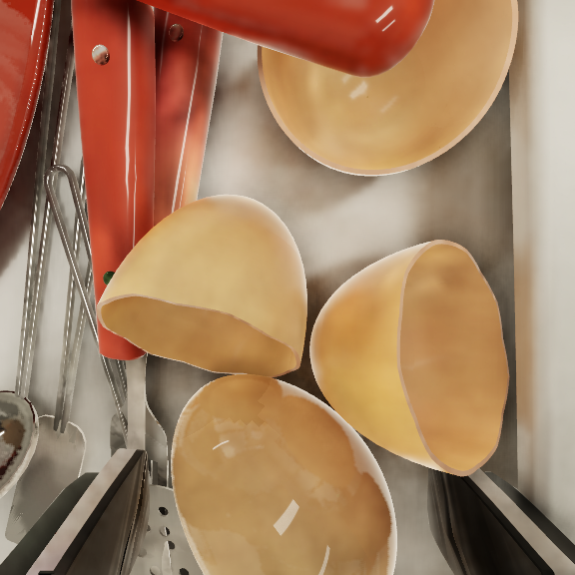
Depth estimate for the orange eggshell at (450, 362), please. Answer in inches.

4

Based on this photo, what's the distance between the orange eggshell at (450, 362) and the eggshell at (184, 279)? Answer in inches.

3

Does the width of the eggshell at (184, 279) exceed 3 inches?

No

